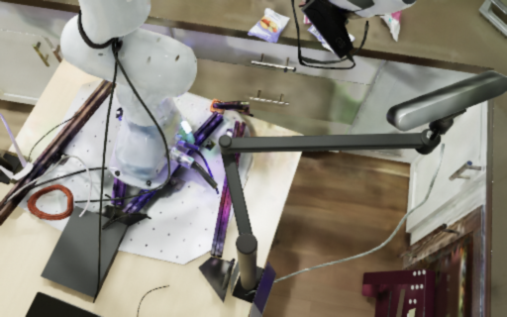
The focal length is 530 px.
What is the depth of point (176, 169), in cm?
128.3
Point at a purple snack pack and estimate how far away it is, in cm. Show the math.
Location: (267, 24)
Opposite edges: (258, 20), (280, 32)
Size in the image = sqrt((280 - 258)^2 + (32 - 20)^2) = 25 px
Real size ≈ 6.5 cm
Distance from the camera = focal length * real size / size in the image = 530 * 6.5 / 25 = 137.8 cm
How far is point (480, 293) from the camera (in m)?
1.301
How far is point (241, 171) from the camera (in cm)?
128.7
